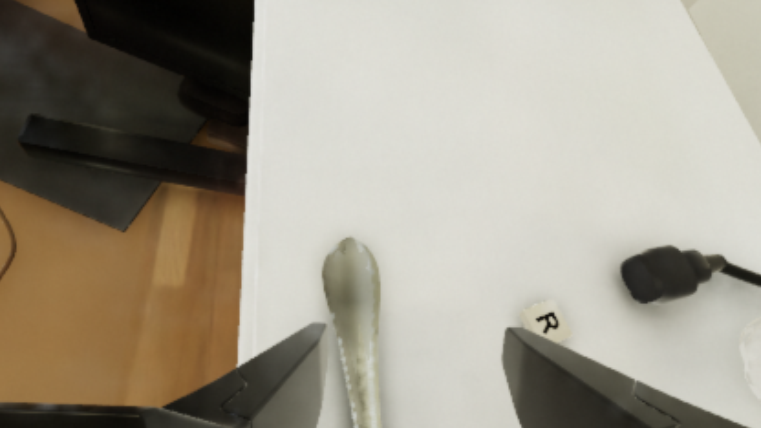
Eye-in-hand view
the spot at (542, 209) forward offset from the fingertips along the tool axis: 136 mm
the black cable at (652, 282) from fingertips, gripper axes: right: 123 mm, down: 19 mm and forward: 101 mm
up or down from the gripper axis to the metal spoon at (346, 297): down
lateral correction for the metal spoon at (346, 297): left
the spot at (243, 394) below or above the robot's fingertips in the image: below
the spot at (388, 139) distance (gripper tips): 144 mm
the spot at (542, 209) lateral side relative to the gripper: right
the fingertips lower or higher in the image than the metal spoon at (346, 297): lower
